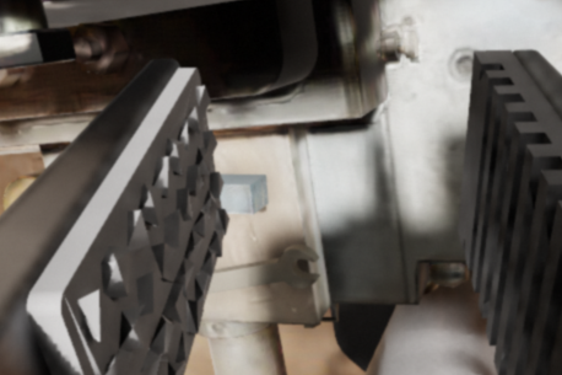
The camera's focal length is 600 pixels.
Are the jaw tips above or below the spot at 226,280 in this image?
In the image, the jaw tips are above the spot at 226,280.
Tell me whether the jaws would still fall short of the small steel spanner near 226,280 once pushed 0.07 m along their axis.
yes
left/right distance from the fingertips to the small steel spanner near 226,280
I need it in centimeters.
About 5 cm left.
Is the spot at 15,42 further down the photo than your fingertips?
No.
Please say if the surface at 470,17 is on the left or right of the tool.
Right for the surface at 470,17.
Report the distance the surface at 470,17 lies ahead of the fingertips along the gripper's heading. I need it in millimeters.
About 168 mm, forward only.
